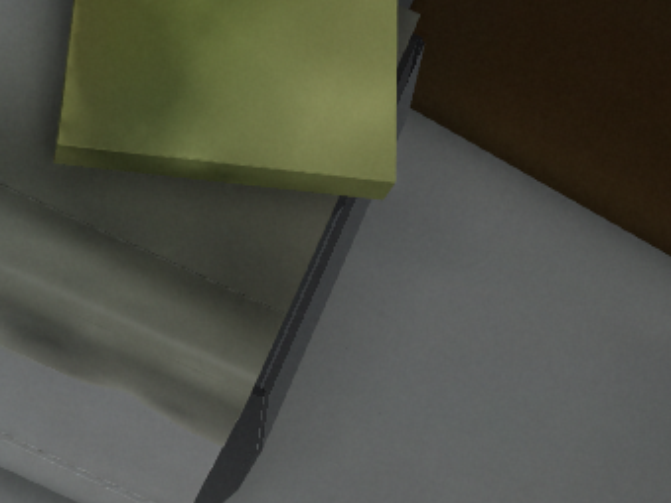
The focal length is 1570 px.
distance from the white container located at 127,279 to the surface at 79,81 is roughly 45 millimeters
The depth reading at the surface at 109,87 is 347 millimeters.
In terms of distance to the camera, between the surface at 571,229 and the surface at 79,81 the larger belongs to the surface at 571,229.
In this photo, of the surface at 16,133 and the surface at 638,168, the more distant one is the surface at 638,168.
